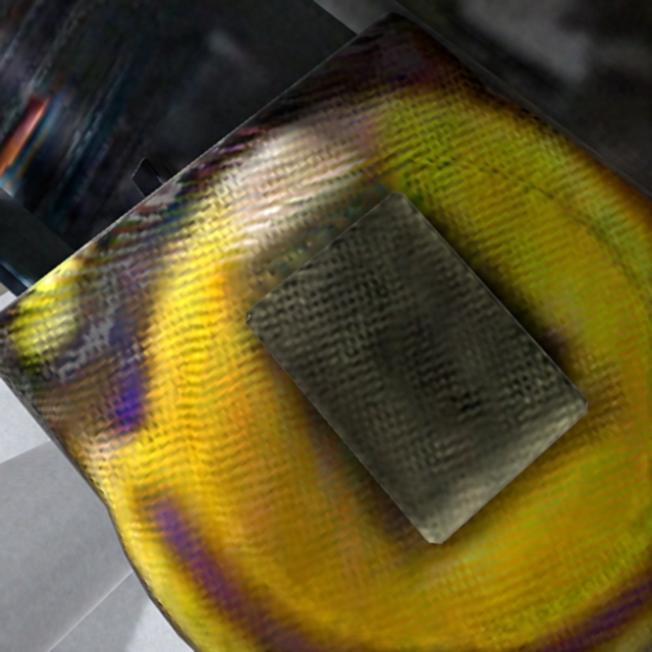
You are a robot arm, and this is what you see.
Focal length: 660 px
**Question:** So which is further, the point at [224, 15] or the point at [456, 284]?
a: the point at [224, 15] b: the point at [456, 284]
**Answer:** a

**Question:** Roughly how far is the point at [431, 154] from the point at [224, 15] in the actual scene?
a: 31 mm b: 65 mm
**Answer:** b

**Question:** Estimate the distance between the camera and the point at [98, 160].
a: 192 mm b: 123 mm
**Answer:** b

**Question:** what is distance of the point at [431, 154] to the camera
a: 36 mm b: 69 mm
**Answer:** b

**Question:** How distant is the point at [134, 224] from the point at [98, 160]?
a: 35 mm b: 20 mm c: 11 mm d: 63 mm
**Answer:** d

